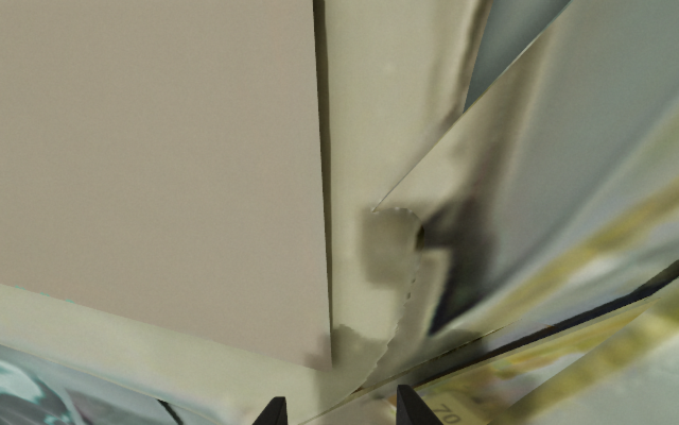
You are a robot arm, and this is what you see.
What's the distance between the gripper's fingertips and the surface at (472, 150) (cm)? Roughly is fine. Use a full sentence.
Answer: The distance separating the surface at (472, 150) from the fingertips is 9 centimetres.
What is the distance that the fingertips are from the surface at (25, 320) (cm)? Roughly is fine. Use a full sentence.
Answer: Distance from the claw tips to the surface at (25, 320) is estimated at 32 centimetres.
Which way should you move, and how far in each direction, so you point directly at the surface at (120, 198) (cm)? Roughly is fine. Use a full sentence.
Answer: The sideways and vertical offset from the gripper's axis to the surface at (120, 198) is 10 centimetres left and 3 centimetres up.
How much approach distance remains between the fingertips and the surface at (120, 198) (cm)? Roughly is fine. Use a full sentence.
Answer: The approach-axis offset between the TCP and the surface at (120, 198) is 10 centimetres.
